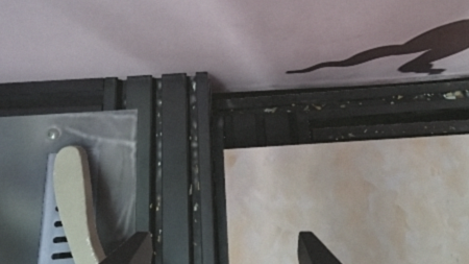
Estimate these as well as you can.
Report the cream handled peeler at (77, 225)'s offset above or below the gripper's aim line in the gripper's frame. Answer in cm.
Down 5.1 cm.

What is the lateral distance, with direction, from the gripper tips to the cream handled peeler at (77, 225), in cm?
Left 10.5 cm.

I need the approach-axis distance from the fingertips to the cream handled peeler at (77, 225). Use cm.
~6.2 cm.

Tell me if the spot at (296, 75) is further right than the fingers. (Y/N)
Y.

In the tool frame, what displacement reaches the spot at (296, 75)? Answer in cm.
Right 6.2 cm; up 3.7 cm; forward 16.4 cm.

